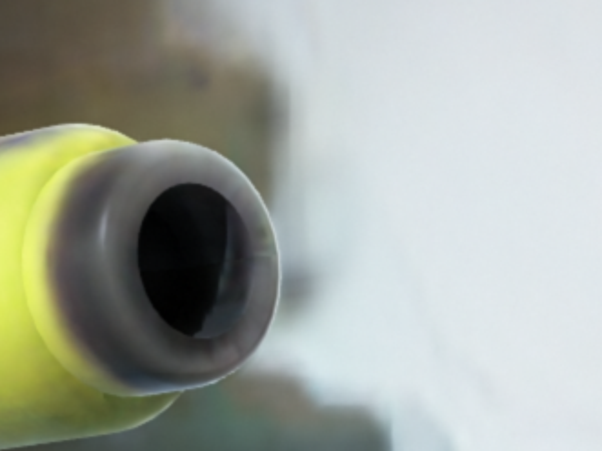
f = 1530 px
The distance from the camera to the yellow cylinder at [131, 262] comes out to 203 millimetres.
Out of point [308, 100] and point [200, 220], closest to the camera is point [200, 220].
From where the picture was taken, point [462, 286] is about 256 millimetres away.
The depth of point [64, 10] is 330 millimetres.
